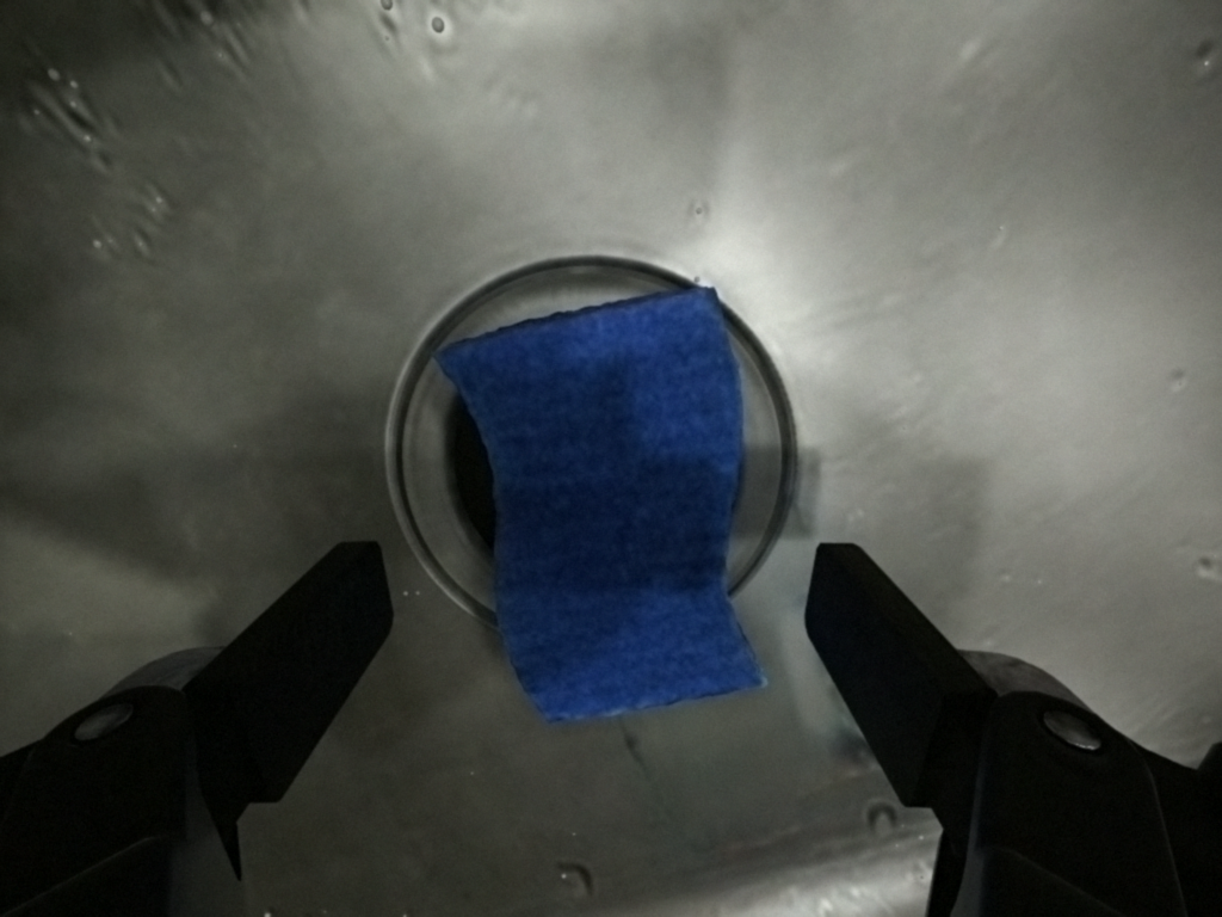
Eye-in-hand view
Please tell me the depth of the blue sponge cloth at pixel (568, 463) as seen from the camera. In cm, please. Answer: 11.3 cm
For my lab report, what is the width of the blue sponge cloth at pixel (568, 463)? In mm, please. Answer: 63 mm
